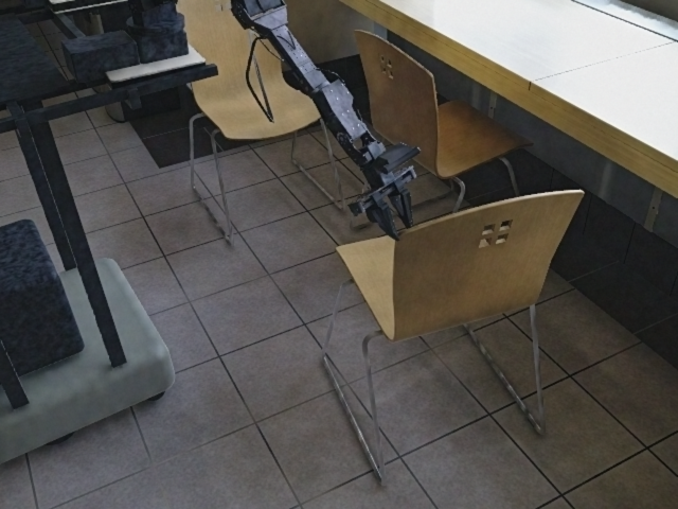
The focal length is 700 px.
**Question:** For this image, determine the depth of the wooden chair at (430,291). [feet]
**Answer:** 5.0ft

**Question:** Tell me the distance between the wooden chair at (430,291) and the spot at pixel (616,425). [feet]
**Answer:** 2.7ft

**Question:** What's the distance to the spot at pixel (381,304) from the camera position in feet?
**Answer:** 5.7ft

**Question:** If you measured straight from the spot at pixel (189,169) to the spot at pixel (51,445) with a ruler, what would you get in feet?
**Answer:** 4.9ft

